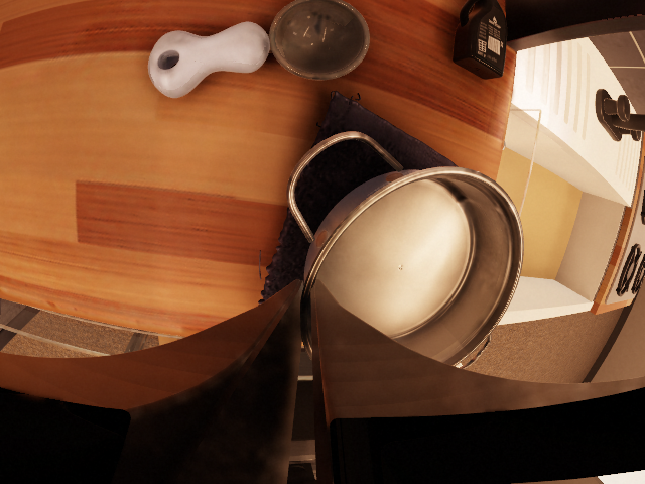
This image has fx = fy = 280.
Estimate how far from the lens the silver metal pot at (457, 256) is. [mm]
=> 126
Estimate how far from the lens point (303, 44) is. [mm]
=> 95
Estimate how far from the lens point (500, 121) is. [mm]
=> 129
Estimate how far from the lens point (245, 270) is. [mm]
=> 125
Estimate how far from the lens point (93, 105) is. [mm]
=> 83
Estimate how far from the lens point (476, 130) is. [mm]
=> 128
